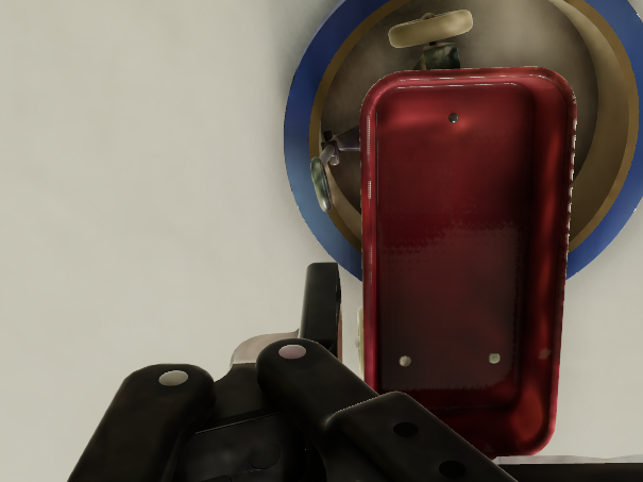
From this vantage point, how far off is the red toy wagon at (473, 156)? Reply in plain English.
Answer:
The distance from the camera to the red toy wagon at (473, 156) comes out to 19.0 cm.
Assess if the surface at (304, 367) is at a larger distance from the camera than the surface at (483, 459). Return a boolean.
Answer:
True
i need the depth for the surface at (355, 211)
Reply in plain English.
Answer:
Relative to the camera, the surface at (355, 211) sits at a depth of 22.0 cm.
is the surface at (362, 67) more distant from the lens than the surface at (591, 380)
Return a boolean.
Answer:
False
